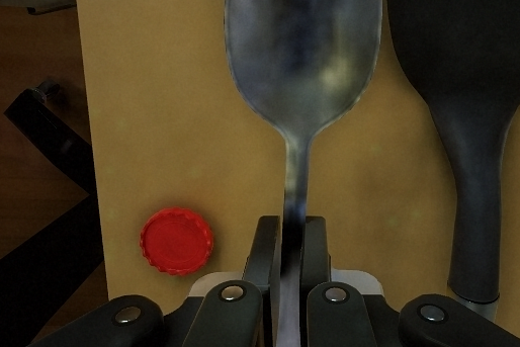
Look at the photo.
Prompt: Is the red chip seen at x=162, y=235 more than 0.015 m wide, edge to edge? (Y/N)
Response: Y

